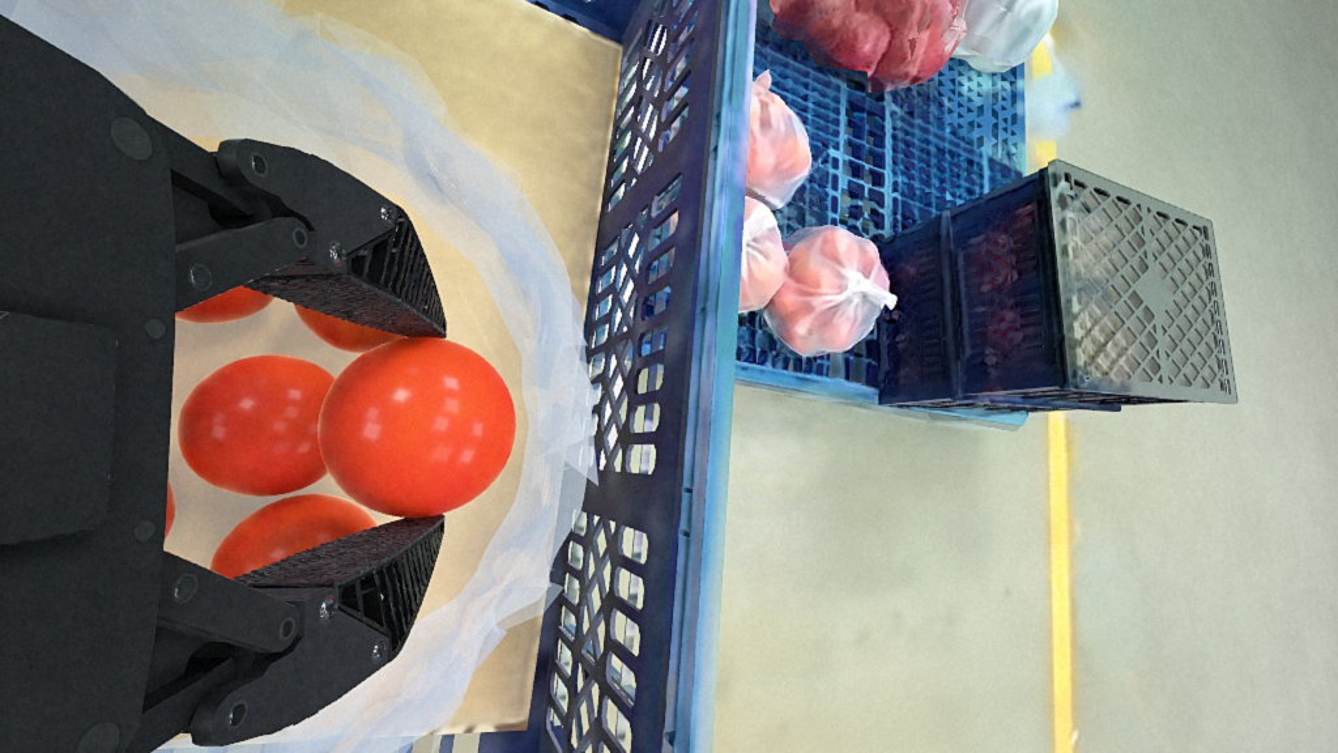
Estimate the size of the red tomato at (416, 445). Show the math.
Real size ≈ 5.6 cm
Edge pixels: (416, 337), (416, 517)
Apparent size = 517 - 337 = 180 px
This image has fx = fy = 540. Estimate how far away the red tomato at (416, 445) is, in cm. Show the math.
Depth = focal length · real size / apparent size = 540 · 5.6 / 180 = 16.8 cm
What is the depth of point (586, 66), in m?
0.36
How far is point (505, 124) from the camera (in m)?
0.33
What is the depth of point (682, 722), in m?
0.18
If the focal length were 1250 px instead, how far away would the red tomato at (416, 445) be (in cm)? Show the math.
Depth = focal length · real size / apparent size = 1250 · 5.6 / 180 = 38.9 cm
